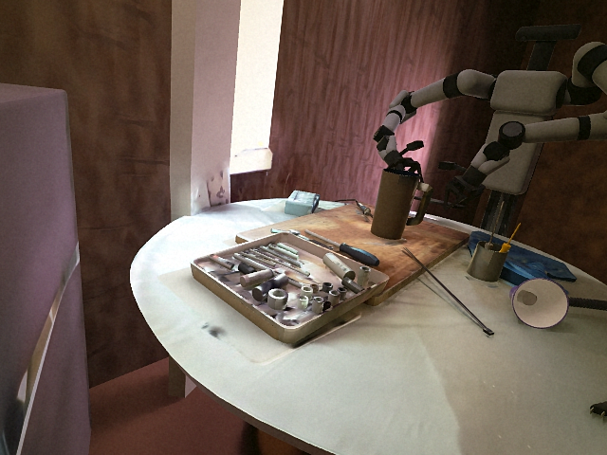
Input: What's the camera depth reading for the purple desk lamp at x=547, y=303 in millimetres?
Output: 836 millimetres
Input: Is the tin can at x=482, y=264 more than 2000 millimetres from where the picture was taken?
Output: no
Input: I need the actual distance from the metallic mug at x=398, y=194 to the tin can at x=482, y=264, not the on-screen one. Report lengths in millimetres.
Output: 290 millimetres
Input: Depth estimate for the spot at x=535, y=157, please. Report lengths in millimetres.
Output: 1334 millimetres
